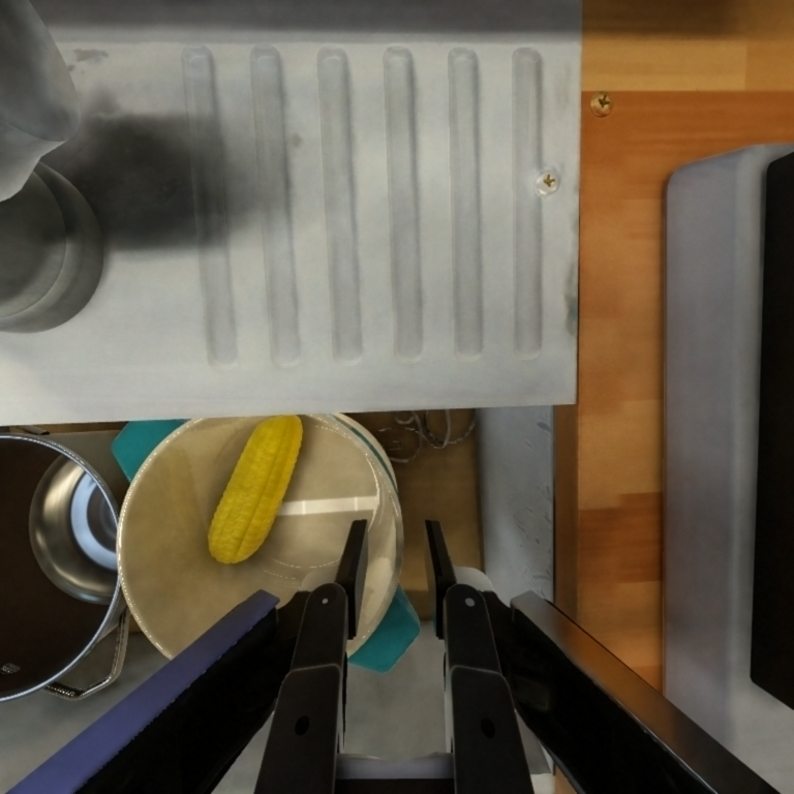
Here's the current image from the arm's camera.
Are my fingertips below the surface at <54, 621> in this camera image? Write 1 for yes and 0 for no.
0.
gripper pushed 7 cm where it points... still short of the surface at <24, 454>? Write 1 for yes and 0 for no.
0
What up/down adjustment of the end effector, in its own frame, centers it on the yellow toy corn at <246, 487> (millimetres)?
Move the gripper 19 mm up.
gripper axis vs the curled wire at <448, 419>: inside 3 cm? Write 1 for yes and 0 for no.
0
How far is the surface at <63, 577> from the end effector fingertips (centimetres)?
Around 23.1 cm, I'd say.
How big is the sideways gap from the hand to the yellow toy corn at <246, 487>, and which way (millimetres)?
Looks like 81 mm to the left.
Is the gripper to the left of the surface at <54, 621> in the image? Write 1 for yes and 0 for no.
0
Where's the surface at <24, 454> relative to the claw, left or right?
Easy: left.
